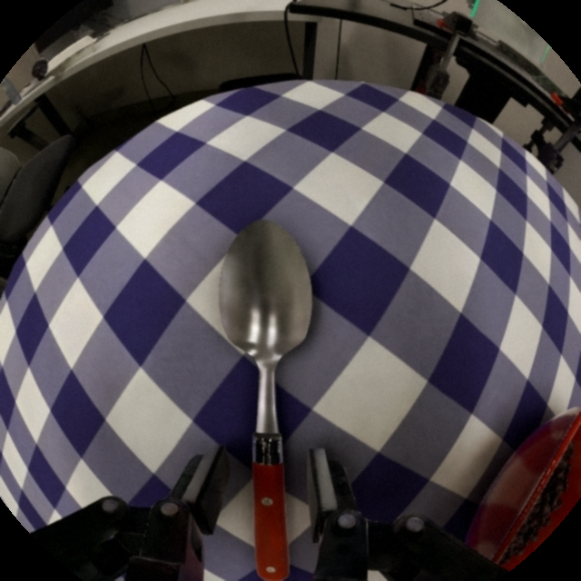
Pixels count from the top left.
left or right to line up w/ point (90,330)?
Answer:
left
vertical distance from gripper axis to the spoon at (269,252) (gripper frame), in centimeters? Number only. Count up as positive.
Answer:
9.2
sideways move needed to align with point (341,221), in centimeters? Number only. Positive means left.
Answer:
-3.9
how much to move the arm left or right and up or down so it lines up with point (516,307)
(in centimeters) Number only. Count left and up as positive.
Answer:
[-16.4, 6.4]
Is the spoon still farther away than 4.1 centimetres along the line the tool tip is pointing?
Answer:
No
